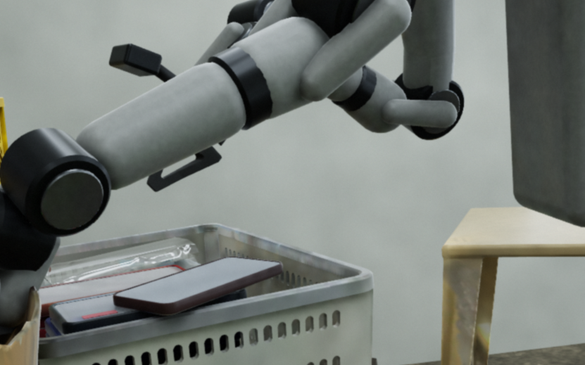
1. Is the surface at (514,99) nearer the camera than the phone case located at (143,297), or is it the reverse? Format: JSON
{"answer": "phone case located at (143,297)"}
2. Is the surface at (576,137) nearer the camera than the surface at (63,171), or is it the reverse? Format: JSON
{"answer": "surface at (63,171)"}
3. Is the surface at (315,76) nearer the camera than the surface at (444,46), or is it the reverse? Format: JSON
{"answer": "surface at (315,76)"}
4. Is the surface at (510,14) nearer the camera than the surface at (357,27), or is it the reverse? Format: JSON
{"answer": "surface at (357,27)"}
